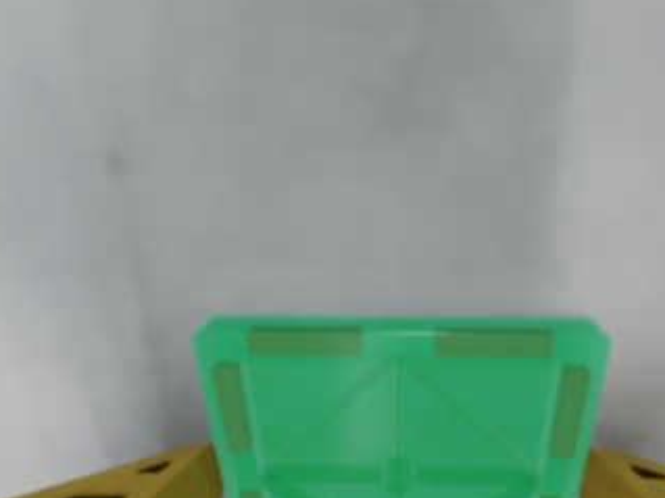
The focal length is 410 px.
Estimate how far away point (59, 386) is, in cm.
9.2
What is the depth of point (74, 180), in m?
0.07
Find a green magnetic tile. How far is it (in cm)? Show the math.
Location: (497, 440)
Endpoints: (217, 456), (585, 459)
Size in pixels = √((585 − 217)² + (459 − 456)²) = 368 px
Real size ≈ 7.4 cm
Distance from the camera = focal length × real size / size in pixels = 410 × 7.4 / 368 = 8.2 cm
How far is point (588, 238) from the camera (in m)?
0.07
